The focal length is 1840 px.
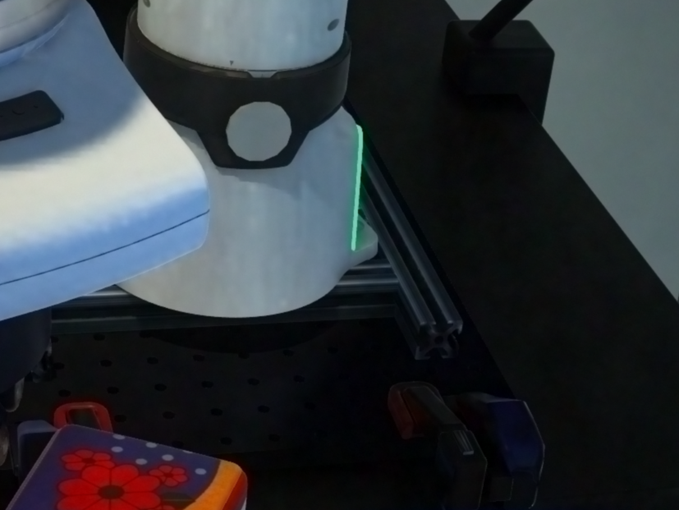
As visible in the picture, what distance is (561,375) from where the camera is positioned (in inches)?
41.66

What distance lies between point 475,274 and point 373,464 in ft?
0.704

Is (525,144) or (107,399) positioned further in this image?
(525,144)

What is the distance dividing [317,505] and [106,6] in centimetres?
61.8

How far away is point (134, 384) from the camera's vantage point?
985 mm

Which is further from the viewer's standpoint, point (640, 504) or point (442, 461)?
point (640, 504)

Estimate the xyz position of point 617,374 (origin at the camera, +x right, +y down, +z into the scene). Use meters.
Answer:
(0.162, 0.069, 1.066)

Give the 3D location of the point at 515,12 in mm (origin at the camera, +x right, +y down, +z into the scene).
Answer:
(128, -176, 1338)

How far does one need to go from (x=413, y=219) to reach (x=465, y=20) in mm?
279

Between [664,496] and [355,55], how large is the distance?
0.538 metres

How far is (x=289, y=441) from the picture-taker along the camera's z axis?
0.956 meters

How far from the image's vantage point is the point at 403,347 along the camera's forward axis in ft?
3.422

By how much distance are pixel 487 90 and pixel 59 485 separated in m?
0.753

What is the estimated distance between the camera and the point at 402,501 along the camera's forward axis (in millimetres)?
943

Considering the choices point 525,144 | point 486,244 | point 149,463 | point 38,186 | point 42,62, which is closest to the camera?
point 38,186

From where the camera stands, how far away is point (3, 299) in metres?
0.350

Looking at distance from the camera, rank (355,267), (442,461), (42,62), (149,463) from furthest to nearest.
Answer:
(355,267), (442,461), (149,463), (42,62)

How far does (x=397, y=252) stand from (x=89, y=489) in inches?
17.02

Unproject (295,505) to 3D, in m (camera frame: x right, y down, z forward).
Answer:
(-0.022, 0.127, 0.931)

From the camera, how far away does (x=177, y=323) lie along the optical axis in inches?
40.67

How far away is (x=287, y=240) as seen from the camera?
1.001 metres

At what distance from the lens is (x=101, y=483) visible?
0.683 m

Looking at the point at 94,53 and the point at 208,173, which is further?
the point at 208,173
